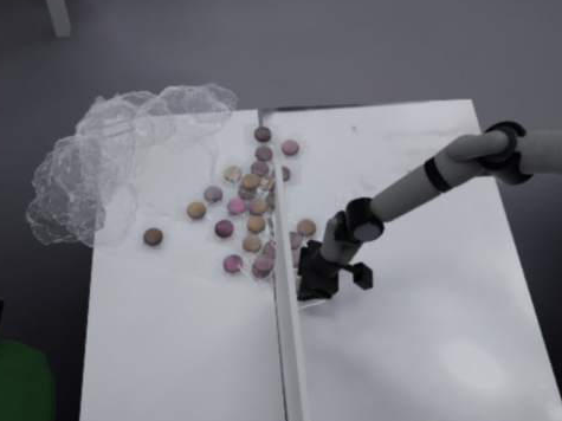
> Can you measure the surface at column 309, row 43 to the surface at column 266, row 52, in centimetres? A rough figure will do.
17 centimeters
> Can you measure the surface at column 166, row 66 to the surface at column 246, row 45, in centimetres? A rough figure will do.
32 centimeters
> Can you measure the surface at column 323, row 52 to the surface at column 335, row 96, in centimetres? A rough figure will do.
23 centimeters
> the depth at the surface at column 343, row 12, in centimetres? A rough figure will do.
319 centimeters
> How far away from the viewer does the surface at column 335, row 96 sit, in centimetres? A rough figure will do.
294 centimeters
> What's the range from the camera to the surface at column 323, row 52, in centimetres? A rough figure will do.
306 centimeters
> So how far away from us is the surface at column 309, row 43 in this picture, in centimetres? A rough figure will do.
309 centimeters
